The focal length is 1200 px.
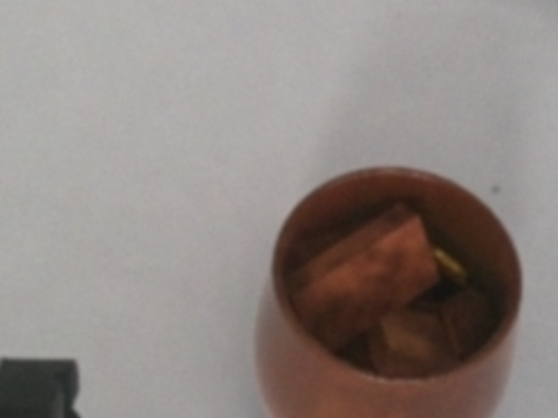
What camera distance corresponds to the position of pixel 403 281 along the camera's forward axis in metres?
0.34

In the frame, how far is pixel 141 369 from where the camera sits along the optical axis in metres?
0.38

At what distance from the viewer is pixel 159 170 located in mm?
426

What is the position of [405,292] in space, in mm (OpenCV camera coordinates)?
(36, 23, 337)

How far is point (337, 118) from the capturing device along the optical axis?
441mm

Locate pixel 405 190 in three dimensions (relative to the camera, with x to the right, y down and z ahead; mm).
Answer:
(36, -5, 338)

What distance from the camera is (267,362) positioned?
0.33m

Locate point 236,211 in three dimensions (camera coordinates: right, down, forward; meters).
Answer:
(-0.015, 0.001, 0.418)

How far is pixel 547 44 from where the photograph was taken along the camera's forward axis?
1.524 ft

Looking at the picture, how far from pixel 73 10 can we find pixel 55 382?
0.33m

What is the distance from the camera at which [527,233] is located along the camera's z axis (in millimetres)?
416

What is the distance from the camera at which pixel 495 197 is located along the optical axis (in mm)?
424

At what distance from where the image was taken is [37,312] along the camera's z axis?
1.293 ft
